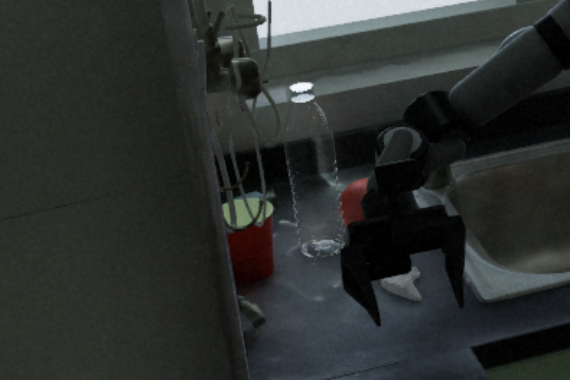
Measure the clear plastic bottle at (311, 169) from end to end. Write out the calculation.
True size ≈ 20.2 cm
Opposite edges: (303, 102), (323, 257)
Size in the image = sqrt((323 - 303)^2 + (257 - 102)^2) = 156 px
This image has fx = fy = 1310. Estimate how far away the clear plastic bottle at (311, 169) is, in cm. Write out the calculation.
Distance = focal length * true size / size in the image = 1310 * 20.2 / 156 = 169.6 cm
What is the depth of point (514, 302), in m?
1.505
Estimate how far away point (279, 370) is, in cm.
141.5
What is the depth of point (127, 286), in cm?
95.0
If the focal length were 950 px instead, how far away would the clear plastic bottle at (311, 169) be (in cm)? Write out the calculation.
Distance = focal length * true size / size in the image = 950 * 20.2 / 156 = 123.0 cm
